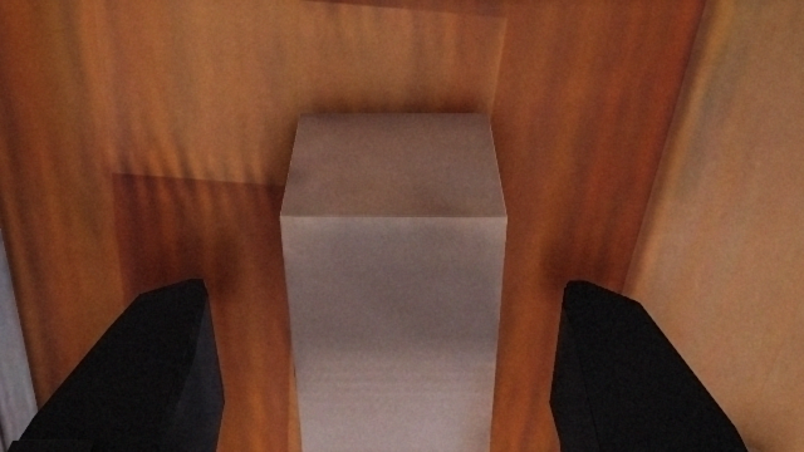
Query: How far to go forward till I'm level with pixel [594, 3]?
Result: 18 millimeters
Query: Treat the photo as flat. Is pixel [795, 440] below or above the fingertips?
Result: Below
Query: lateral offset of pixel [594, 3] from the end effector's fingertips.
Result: Right by 30 millimeters
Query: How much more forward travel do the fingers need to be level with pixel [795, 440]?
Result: 18 millimeters
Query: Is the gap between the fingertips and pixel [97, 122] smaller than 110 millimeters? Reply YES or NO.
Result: YES
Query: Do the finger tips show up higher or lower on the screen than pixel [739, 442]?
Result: Higher
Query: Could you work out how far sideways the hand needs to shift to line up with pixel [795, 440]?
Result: Right by 82 millimeters
